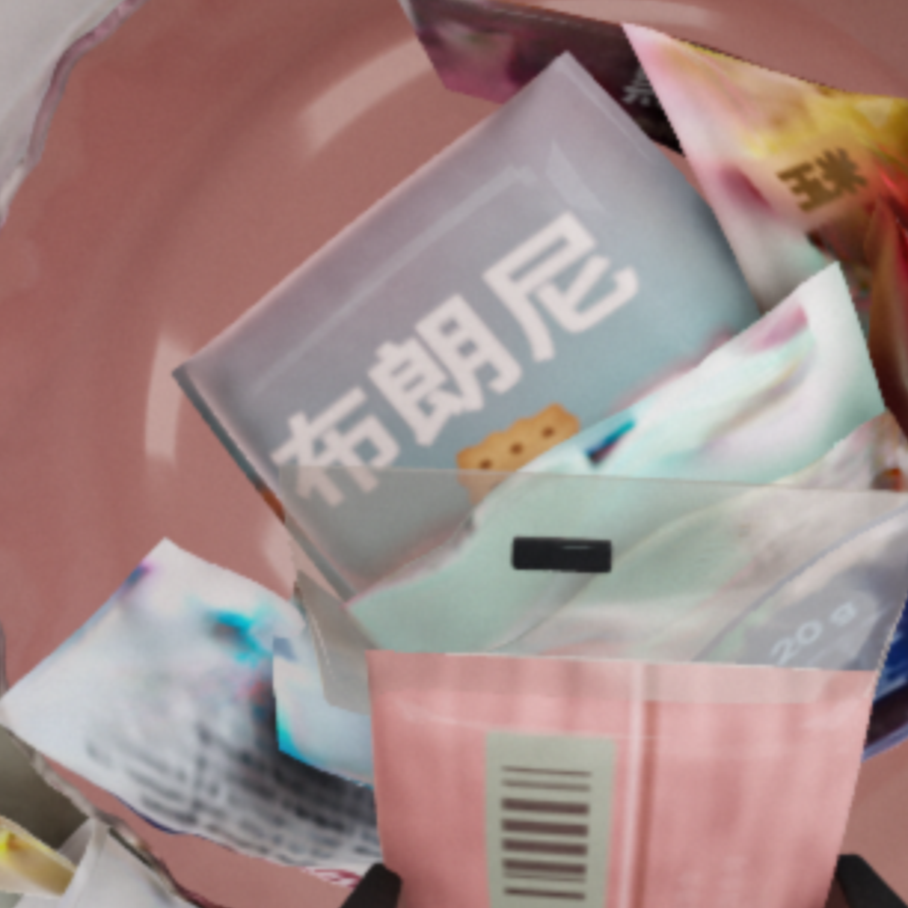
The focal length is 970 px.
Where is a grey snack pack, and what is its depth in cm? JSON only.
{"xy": [402, 348], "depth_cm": 15.9}
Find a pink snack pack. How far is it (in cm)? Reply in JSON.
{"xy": [600, 636], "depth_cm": 9.8}
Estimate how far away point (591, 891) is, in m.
0.105
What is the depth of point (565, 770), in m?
0.098
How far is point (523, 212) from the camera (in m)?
0.149
